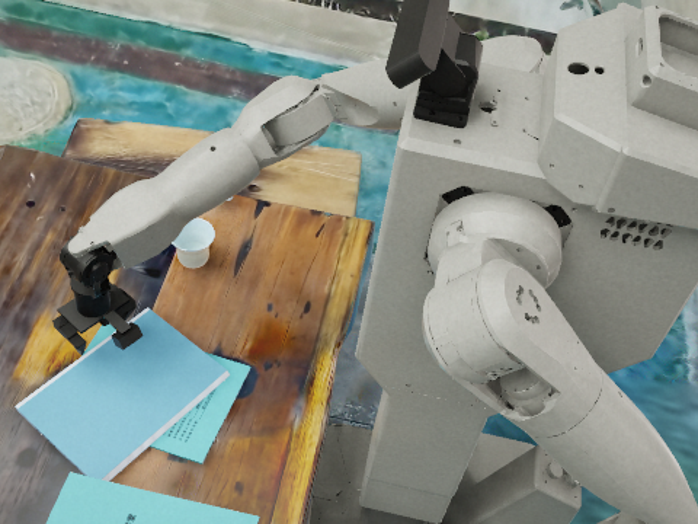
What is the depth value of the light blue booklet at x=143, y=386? around 158 centimeters
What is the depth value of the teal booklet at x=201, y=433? around 154 centimeters
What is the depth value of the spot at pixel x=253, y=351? around 166 centimeters
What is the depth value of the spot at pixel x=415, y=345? around 125 centimeters
